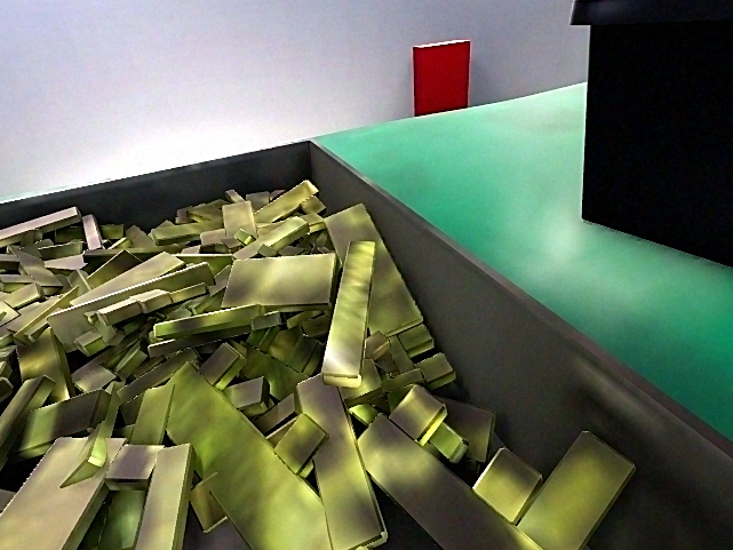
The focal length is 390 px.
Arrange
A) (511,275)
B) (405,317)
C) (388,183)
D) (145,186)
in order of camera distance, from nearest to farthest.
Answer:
(405,317)
(511,275)
(145,186)
(388,183)

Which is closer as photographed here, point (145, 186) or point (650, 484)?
point (650, 484)

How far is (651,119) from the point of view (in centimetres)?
13.3

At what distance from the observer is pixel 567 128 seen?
28.9cm

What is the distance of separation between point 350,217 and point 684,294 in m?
0.111

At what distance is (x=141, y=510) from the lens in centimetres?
7.0

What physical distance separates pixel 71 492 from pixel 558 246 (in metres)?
0.164

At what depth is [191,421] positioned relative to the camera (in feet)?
0.259

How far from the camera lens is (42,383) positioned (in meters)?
0.086

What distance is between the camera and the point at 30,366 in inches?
3.75

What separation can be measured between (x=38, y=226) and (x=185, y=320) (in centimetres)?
10.4

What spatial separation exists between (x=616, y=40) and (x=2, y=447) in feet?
0.643

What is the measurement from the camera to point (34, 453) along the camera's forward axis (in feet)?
0.255

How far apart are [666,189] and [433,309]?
103 millimetres

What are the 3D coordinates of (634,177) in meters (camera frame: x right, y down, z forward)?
(0.100, -0.037, 0.147)

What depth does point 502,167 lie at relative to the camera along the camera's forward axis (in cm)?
23.6

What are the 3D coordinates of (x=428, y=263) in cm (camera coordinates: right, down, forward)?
(1.6, -0.3, 10.4)

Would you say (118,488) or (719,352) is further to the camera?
(719,352)

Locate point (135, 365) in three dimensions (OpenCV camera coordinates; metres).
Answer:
(-0.058, 0.022, 0.099)

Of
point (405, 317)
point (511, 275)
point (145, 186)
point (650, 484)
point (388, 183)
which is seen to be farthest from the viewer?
point (388, 183)

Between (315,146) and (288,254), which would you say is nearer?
(288,254)

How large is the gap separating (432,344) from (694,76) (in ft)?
0.373

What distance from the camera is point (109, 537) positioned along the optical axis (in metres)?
0.069
